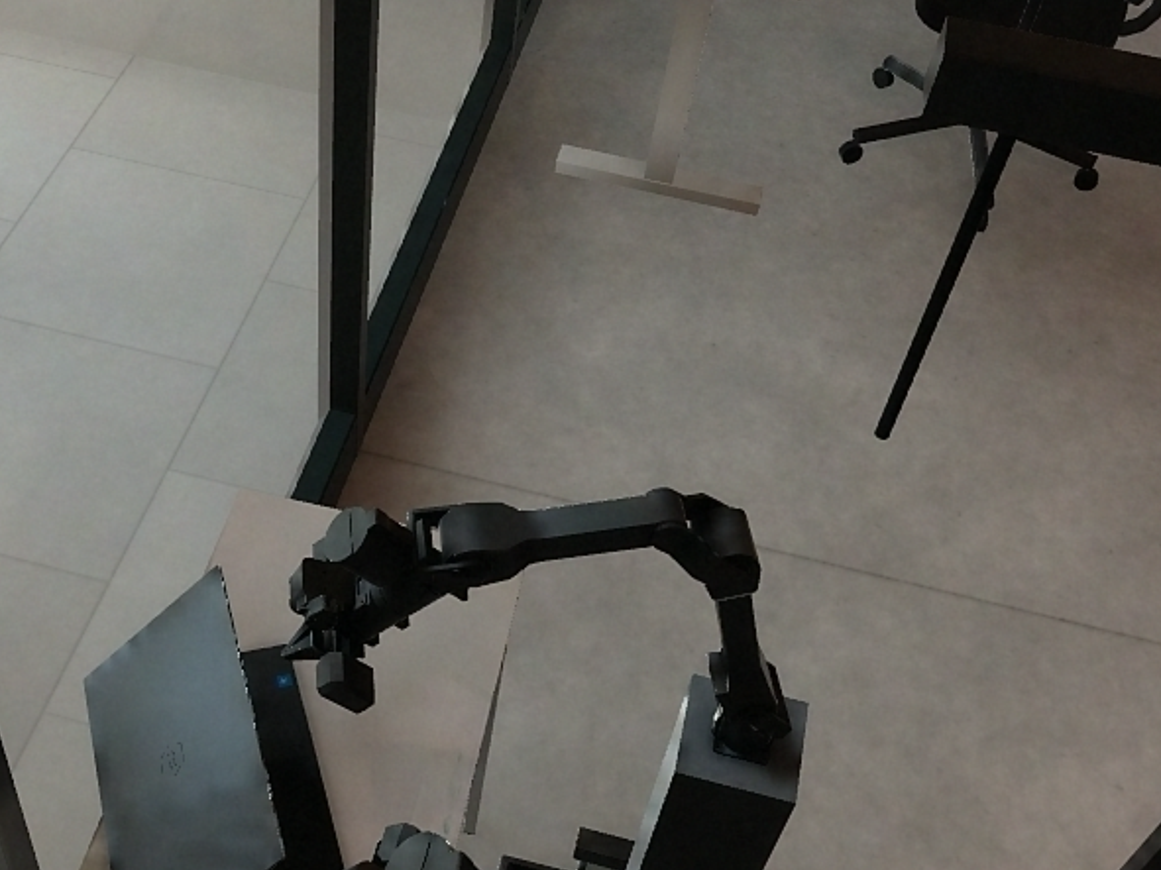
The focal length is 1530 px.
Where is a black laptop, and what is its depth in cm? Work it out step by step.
Location: (205, 804)
Edges: (98, 786), (311, 739)
Size in the image = √((311 − 98)² + (786 − 739)²) = 218 px
True size ≈ 24.9 cm
Distance = focal length × true size ÷ size in the image = 1530 × 24.9 ÷ 218 = 174.8 cm
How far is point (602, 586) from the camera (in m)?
2.926
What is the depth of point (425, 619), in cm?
194.1
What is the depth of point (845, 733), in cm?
274.8
